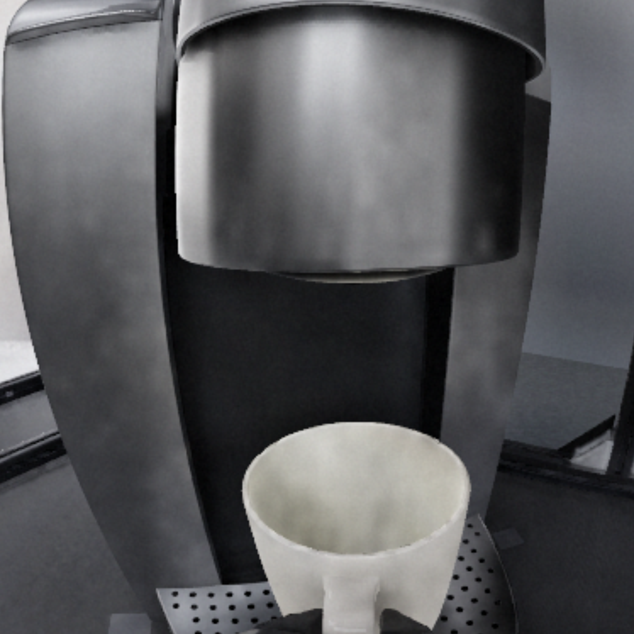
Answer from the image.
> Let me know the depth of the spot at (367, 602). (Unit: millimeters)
108 mm
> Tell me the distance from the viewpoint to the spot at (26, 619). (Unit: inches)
7.5 in
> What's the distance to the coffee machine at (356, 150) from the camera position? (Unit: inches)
3.1 in
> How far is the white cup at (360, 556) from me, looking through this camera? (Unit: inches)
4.5 in
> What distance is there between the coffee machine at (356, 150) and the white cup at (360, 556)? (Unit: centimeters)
10.3 cm
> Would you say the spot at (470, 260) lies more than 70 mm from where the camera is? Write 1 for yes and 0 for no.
1
